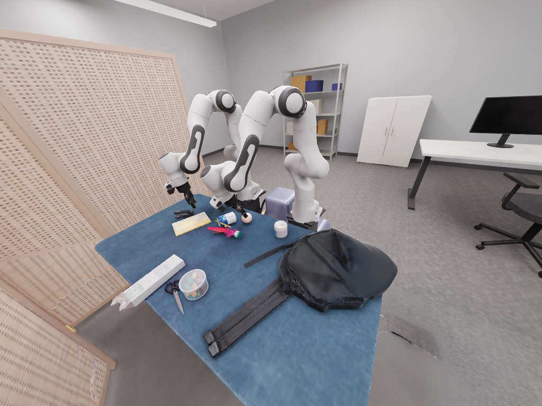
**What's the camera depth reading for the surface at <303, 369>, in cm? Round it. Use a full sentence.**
The surface at <303, 369> sits 51 cm from the camera.

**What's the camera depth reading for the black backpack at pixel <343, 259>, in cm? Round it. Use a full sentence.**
The black backpack at pixel <343, 259> sits 73 cm from the camera.

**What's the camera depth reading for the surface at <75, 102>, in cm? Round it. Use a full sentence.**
The surface at <75, 102> sits 104 cm from the camera.

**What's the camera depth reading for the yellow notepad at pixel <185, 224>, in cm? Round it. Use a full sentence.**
The yellow notepad at pixel <185, 224> sits 112 cm from the camera.

